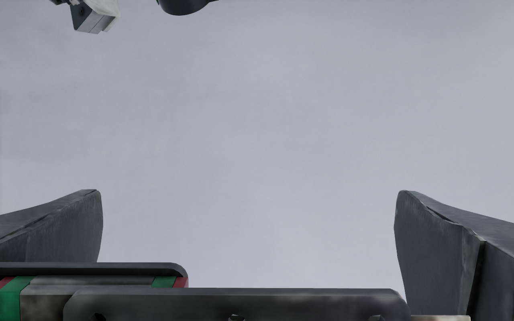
Give me the side offset to the point at (173, 12), measured from the fingertips. Tell me briefly.
Around 7.3 cm left.
How much approach distance remains between the fingertips and the point at (173, 12)? Tell me briefly.
Estimated 39.1 cm.
To aim the TCP right at the point at (173, 12), is that up or down in the image? Tell me briefly.
The gripper should go up.
